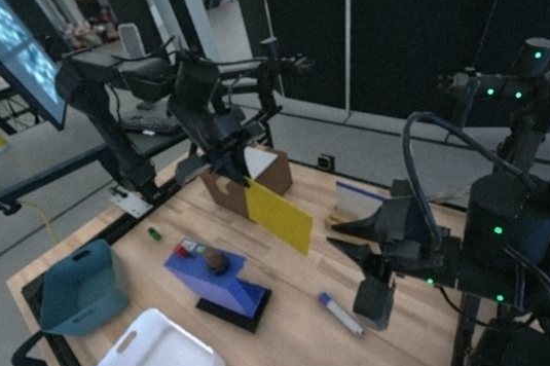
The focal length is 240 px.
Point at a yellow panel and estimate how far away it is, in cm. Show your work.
Pixel: (276, 222)
Edge pixels: (245, 192), (310, 237)
Apparent size = sqrt((310 - 245)^2 + (237 - 192)^2) = 79 px
Real size ≈ 15.8 cm
Distance from the camera = focal length * real size / apparent size = 240 * 15.8 / 79 = 48.0 cm
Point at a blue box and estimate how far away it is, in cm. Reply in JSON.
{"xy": [230, 298], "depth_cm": 40.5}
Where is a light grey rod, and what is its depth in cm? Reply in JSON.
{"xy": [357, 328], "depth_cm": 43.9}
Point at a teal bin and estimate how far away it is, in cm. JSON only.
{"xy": [76, 285], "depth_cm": 62.0}
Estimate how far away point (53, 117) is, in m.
0.763
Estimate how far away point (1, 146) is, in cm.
99.4
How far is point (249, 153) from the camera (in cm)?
69.2
